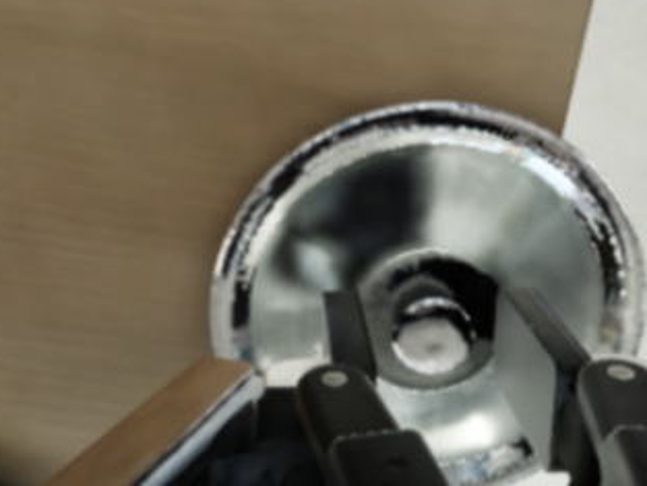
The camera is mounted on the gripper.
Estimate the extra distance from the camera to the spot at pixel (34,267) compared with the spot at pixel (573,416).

Around 44 mm.

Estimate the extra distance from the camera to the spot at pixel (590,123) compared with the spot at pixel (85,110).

Around 720 mm.

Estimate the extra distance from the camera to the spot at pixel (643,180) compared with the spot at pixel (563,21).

Around 744 mm.

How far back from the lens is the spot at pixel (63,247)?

Around 175 mm.

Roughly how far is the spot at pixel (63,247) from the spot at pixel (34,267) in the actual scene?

Around 9 mm.

